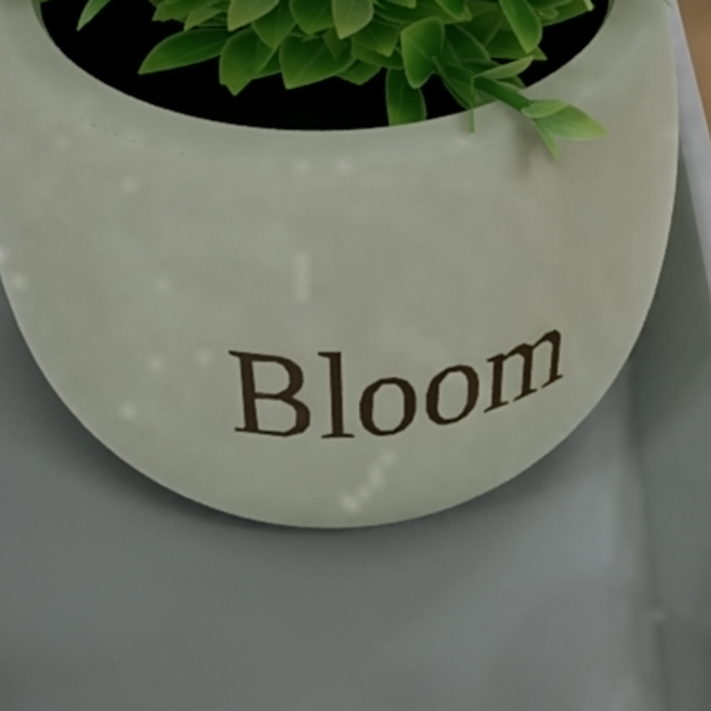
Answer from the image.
Report the horizontal and vertical correction that brings the gripper in line with the potted plant near 181,159. (in centimetres)
Left 3 cm and up 4 cm.

Please give the three-axis offset from the jaws to the spot at 655,150. (in centimetres)
Right 3 cm, up 3 cm and forward 8 cm.

What's the approach-axis offset to the potted plant near 181,159 from the fingertips in centimetres?
5 cm.

